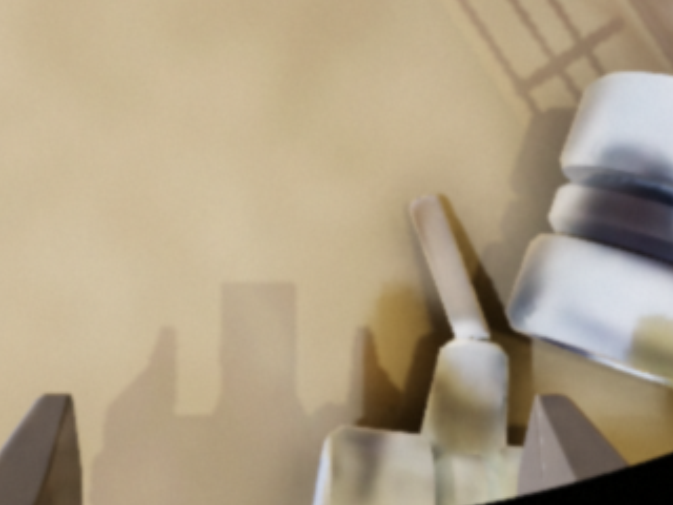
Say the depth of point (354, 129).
It's 0.234 meters away.
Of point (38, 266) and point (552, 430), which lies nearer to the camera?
Closer: point (552, 430)
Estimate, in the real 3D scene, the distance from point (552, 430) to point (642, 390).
Straight line: 0.116 meters.
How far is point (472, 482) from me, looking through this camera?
Roughly 0.202 meters.
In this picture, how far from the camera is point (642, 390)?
Around 0.236 meters.
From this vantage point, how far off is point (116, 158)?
0.231 meters.
